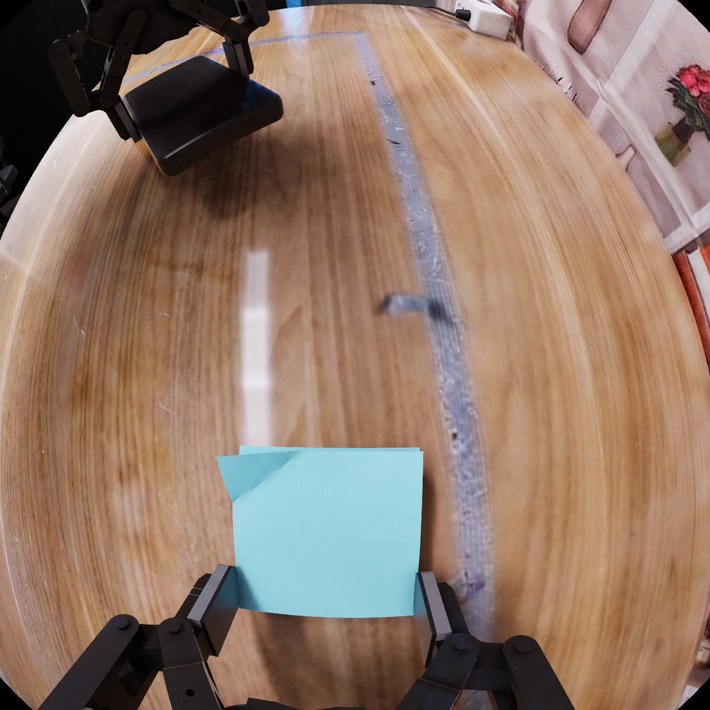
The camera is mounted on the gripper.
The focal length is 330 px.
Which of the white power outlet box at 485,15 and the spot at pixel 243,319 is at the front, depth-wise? spot at pixel 243,319
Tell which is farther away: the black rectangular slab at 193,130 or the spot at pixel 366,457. black rectangular slab at 193,130
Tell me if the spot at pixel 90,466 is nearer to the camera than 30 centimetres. Yes
